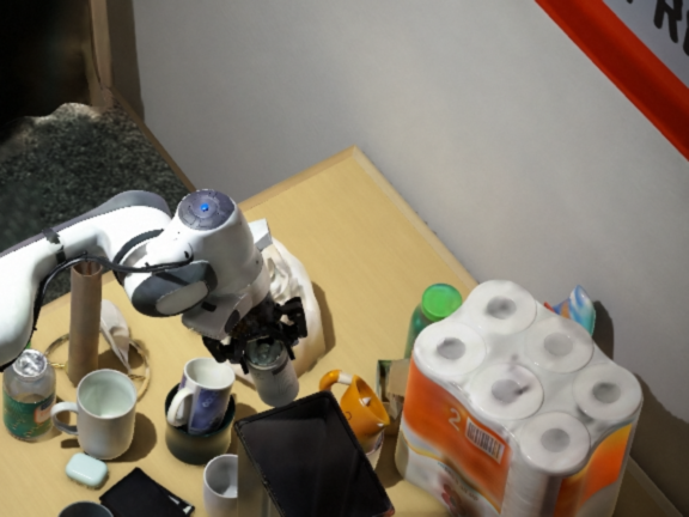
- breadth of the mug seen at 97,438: 0.12 m.
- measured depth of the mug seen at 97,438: 4.96 m.
